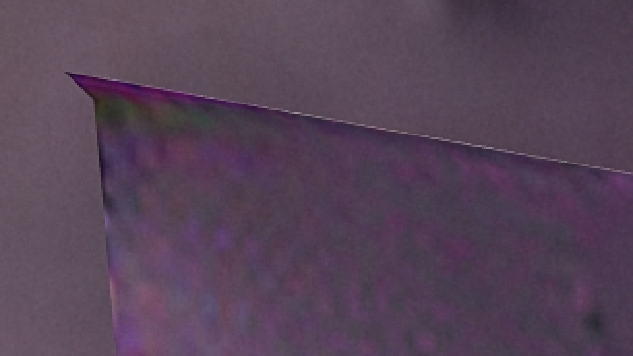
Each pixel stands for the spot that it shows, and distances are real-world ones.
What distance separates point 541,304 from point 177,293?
0.074 ft

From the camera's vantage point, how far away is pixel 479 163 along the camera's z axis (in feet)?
0.29

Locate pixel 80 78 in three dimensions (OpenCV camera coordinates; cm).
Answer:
(-1.4, -0.6, 9.0)

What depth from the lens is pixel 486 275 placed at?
8.9 cm

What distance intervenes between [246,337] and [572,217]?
22mm

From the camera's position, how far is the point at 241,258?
0.297 feet

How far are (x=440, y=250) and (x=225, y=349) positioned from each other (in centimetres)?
1.5

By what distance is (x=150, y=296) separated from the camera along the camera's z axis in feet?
0.30

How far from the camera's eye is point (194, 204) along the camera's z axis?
3.56 inches

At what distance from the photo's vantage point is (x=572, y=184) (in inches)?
3.46

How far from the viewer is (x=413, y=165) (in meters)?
0.09

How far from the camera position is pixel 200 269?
0.09 metres

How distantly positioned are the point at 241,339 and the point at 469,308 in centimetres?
1.4

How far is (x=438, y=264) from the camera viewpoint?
0.09m

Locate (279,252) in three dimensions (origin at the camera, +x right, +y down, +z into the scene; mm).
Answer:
(-2, 5, 90)

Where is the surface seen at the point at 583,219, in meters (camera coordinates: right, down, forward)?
(0.016, 0.003, 0.088)
